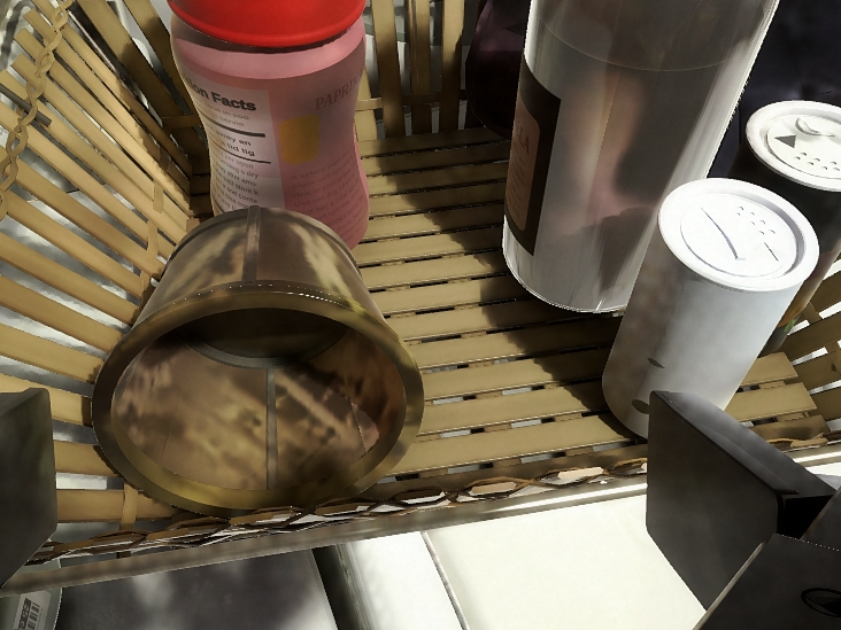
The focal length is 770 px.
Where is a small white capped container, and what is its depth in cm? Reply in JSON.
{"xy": [704, 232], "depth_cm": 20.7}
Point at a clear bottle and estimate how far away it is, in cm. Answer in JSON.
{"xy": [655, 54], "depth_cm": 20.4}
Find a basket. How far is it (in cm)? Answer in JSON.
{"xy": [481, 490], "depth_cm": 17.0}
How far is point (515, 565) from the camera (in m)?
0.248
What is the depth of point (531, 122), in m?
0.248
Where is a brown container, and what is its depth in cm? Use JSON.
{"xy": [271, 399], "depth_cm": 26.2}
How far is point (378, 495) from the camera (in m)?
0.251
